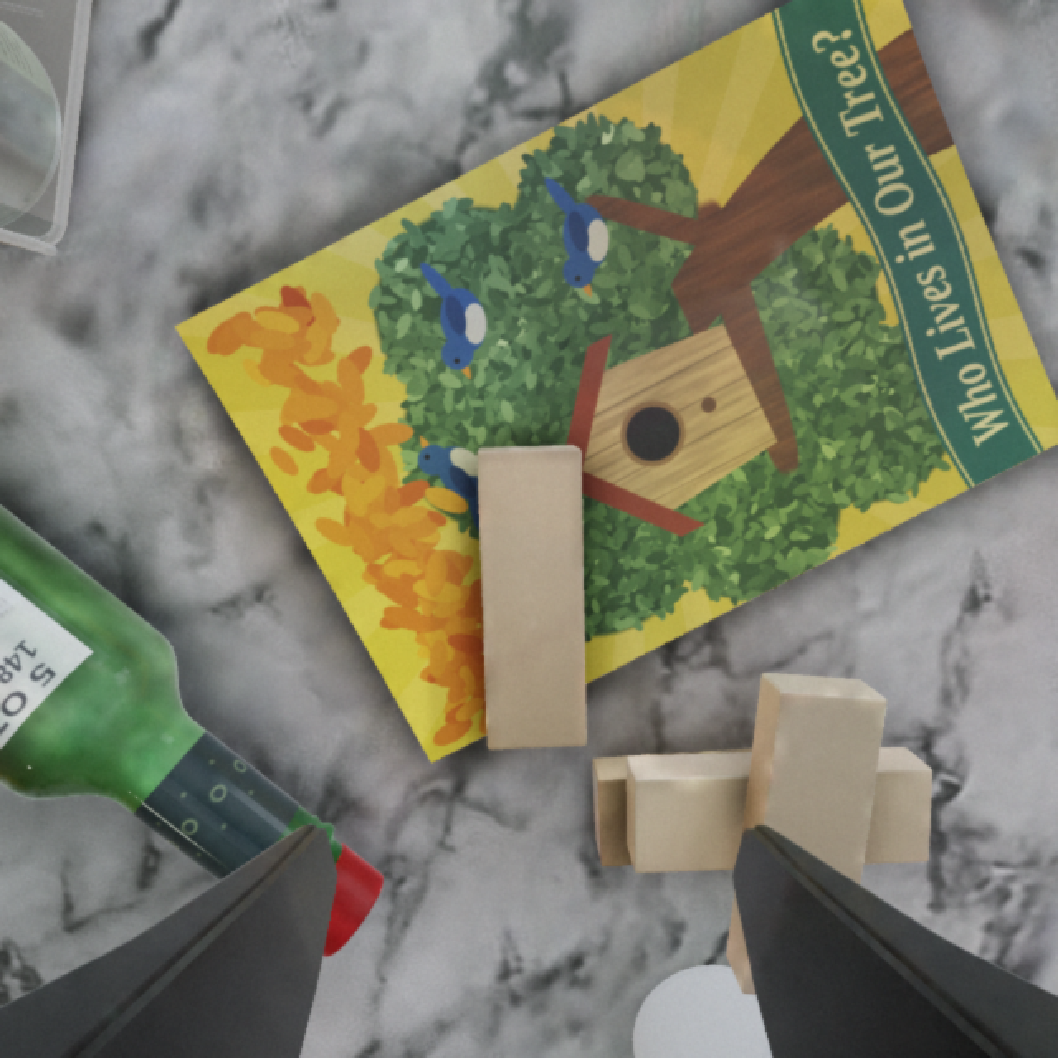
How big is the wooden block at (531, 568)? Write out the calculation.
Real size ~ 7.5 cm
Edges: (529, 446), (535, 746)
Apparent size = sqrt((535 - 529)**2 + (746 - 446)**2) = 300 px
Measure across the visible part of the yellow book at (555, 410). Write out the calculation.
Real size ~ 19.2 cm
Edges: (304, 538), (975, 197)
Apparent size = sqrt((975 - 304)**2 + (538 - 197)**2) = 753 px
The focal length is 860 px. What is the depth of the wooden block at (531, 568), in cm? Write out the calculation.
Depth = focal length * real size / apparent size = 860 * 7.5 / 300 = 21.5 cm
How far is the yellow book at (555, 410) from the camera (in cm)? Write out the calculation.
Depth = focal length * real size / apparent size = 860 * 19.2 / 753 = 21.9 cm
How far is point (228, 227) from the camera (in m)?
0.221
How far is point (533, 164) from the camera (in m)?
0.208
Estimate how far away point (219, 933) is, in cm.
7.1
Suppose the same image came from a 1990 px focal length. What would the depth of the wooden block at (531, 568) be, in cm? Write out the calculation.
Depth = focal length * real size / apparent size = 1990 * 7.5 / 300 = 49.8 cm
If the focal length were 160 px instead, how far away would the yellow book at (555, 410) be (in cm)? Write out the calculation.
Depth = focal length * real size / apparent size = 160 * 19.2 / 753 = 4.1 cm
